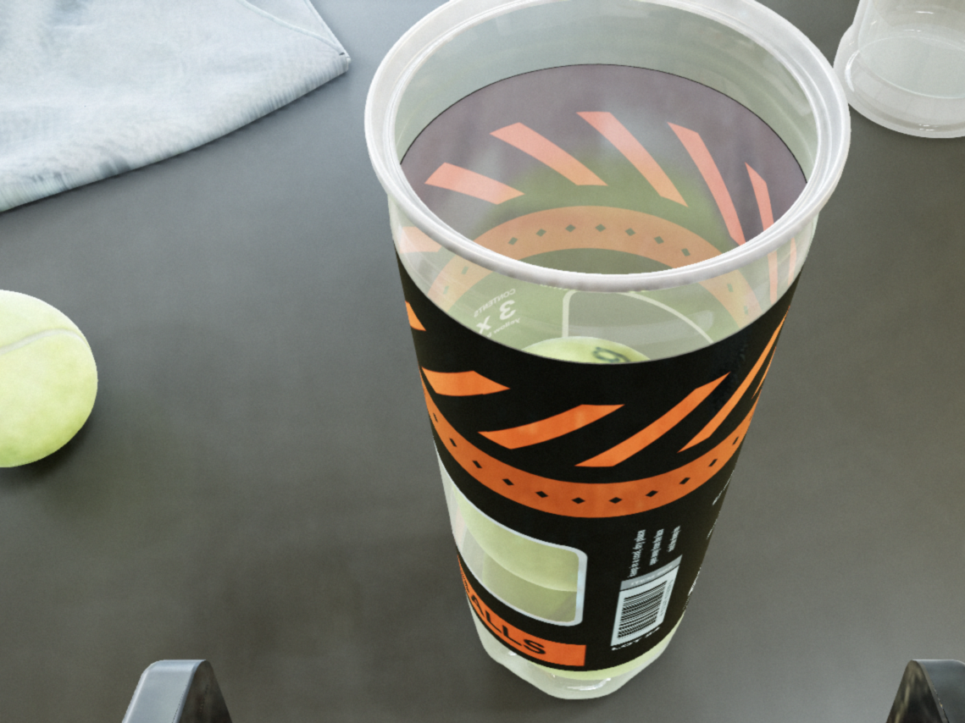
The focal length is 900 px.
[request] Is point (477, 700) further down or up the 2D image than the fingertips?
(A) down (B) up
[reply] (A) down
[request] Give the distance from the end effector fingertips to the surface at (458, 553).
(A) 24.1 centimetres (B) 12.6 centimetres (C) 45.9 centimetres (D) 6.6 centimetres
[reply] (B) 12.6 centimetres
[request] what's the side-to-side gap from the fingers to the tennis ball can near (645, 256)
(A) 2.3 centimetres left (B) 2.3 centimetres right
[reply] (B) 2.3 centimetres right
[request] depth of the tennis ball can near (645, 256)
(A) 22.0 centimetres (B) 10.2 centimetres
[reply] (A) 22.0 centimetres
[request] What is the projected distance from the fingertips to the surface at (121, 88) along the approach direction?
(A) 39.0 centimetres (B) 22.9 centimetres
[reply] (A) 39.0 centimetres
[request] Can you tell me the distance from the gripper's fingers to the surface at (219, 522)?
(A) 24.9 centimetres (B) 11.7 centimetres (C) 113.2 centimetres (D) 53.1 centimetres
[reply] (A) 24.9 centimetres
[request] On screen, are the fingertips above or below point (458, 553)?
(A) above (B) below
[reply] (B) below
